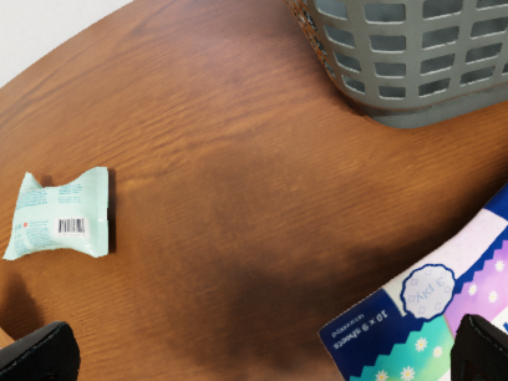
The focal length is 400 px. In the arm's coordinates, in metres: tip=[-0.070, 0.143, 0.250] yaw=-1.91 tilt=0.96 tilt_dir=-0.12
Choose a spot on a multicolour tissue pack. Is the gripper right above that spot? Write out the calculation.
Multicolour tissue pack: pixel (406, 360)
Where the gripper would land: (330, 379)
Gap right in the image ~ 0.042 m
Gap up in the image ~ 0.002 m
Image right, in the arm's axes = (cos(yaw), sin(yaw)) = (cos(-1.91), sin(-1.91)) = (-0.333, -0.943)
Image up, in the arm's axes = (-sin(yaw), cos(yaw)) = (0.943, -0.333)
Move = gap right * image right + gap up * image up = 0.042 * (-0.333, -0.943) + 0.002 * (0.943, -0.333) = (-0.012, -0.040) m
Goal = tip + move = (-0.070, 0.143) + (-0.012, -0.040) = (-0.082, 0.103) m
Length of the move = sqrt((-0.012)**2 + (-0.040)**2) = 0.042 m
Lined up (within 0.02 m)? 0.042 >= 0.02, so no
